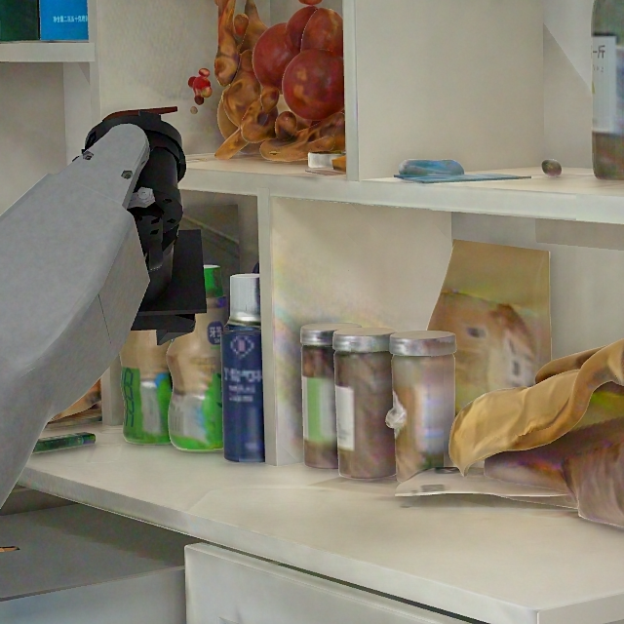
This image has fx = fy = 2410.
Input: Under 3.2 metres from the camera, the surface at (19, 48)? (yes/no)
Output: yes
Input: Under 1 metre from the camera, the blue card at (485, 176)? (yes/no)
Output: no
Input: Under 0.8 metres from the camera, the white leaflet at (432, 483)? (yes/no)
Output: no
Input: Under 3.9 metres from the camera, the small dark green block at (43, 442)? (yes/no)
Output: yes
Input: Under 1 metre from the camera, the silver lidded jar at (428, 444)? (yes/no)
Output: no
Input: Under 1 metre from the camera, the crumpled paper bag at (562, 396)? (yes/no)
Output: no
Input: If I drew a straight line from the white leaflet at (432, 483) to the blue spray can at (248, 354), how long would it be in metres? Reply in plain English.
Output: The Euclidean distance from the white leaflet at (432, 483) to the blue spray can at (248, 354) measures 0.25 metres.
